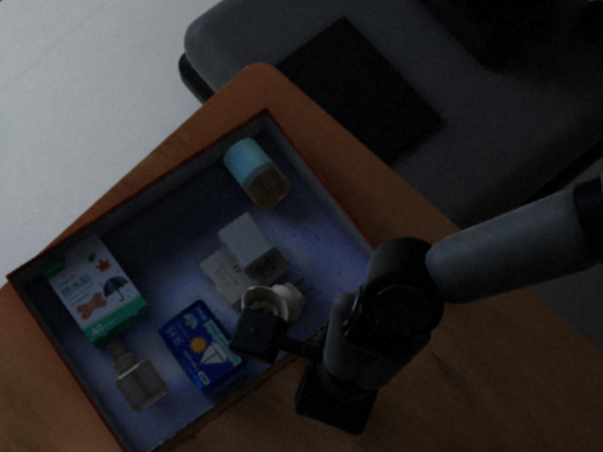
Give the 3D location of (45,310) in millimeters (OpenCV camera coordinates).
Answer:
(-264, 87, 1148)

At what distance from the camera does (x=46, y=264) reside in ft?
3.765

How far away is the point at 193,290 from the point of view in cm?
115.3

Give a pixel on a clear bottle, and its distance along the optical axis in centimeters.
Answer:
(134,373), 109.6 centimeters

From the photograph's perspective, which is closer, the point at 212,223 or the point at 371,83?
the point at 212,223

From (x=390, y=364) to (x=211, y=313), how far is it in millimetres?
249

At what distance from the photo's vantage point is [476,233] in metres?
0.831

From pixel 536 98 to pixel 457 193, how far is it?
0.563 feet

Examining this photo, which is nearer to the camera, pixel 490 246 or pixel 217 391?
pixel 490 246

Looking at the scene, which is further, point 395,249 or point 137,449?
point 137,449

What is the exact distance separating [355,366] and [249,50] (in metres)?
0.642

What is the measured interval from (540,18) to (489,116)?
14.6 cm

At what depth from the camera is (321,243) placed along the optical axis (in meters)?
1.170

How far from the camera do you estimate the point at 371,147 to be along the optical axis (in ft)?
4.614

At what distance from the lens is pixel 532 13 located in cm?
139.6

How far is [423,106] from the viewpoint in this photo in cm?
142.5

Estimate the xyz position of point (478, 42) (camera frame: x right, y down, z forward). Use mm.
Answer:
(225, -234, 1414)

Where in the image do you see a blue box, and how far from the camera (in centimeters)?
(203, 359), 109.6 centimeters

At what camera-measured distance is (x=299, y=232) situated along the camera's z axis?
1.174 m
